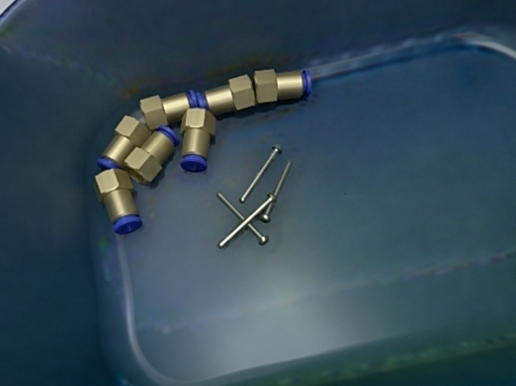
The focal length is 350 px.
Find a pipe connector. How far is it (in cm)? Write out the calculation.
Position in the image: (192, 155)
Endpoints: (191, 172), (200, 108)
Size in pixels = √((200 - 191)² + (172 - 108)²) = 65 px
Physical size ≈ 2.9 cm
Depth = focal length × physical size / size in pixels = 350 × 2.9 / 65 = 15.6 cm
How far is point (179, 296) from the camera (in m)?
0.147
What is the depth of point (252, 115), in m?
0.177
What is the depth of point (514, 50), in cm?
17.3
